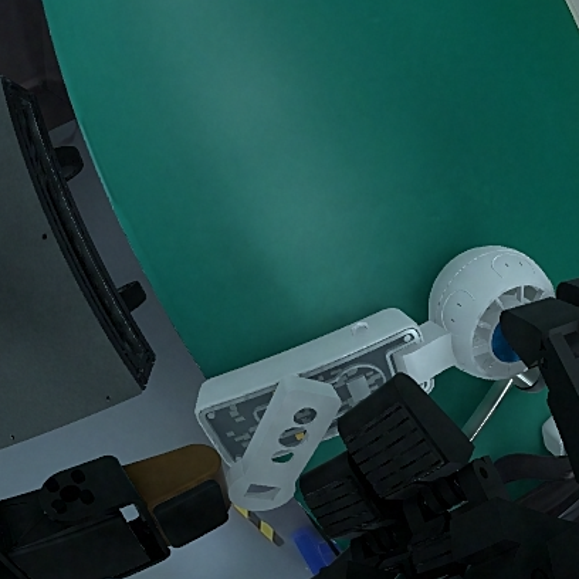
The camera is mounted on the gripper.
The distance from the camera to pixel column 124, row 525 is 76mm.
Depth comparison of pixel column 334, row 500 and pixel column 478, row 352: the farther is pixel column 478, row 352.
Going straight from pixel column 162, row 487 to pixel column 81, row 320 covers 451mm.
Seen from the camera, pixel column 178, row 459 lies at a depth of 98mm.
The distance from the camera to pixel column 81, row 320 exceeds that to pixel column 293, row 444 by 304mm.
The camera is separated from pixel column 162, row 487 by 87mm.
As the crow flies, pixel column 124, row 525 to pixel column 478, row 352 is 139mm.
